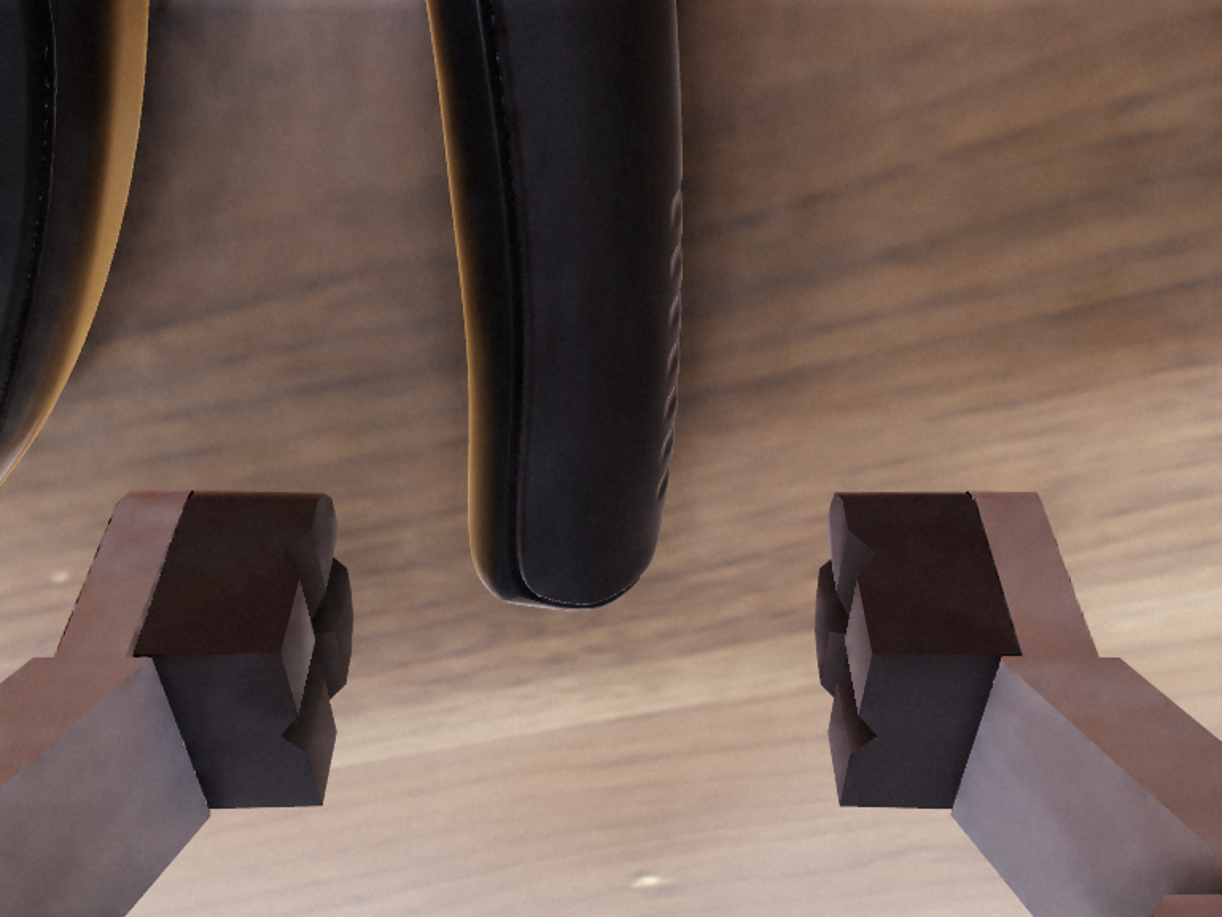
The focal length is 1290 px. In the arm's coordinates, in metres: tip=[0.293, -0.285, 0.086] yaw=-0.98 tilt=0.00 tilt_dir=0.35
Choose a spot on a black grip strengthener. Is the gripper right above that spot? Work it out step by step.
Black grip strengthener: pixel (546, 206)
Spot straight below the gripper: (585, 416)
Gap right in the picture ≈ -0.003 m
Gap up in the picture ≈ 0.020 m
Picture right, in the arm's axes = (cos(yaw), sin(yaw)) = (cos(-0.98), sin(-0.98)) = (0.557, -0.830)
Picture up, in the arm's axes = (-sin(yaw), cos(yaw)) = (0.830, 0.557)
Move = gap right × picture right + gap up × picture up = -0.003 × (0.557, -0.830) + 0.020 × (0.830, 0.557) = (0.015, 0.014) m
Target = tip + move = (0.293, -0.285) + (0.015, 0.014) = (0.308, -0.271) m
Distance to move = √(0.015² + 0.014²) = 0.021 m
Lined up (within 0.02 m)? 0.021 ≥ 0.02, so no
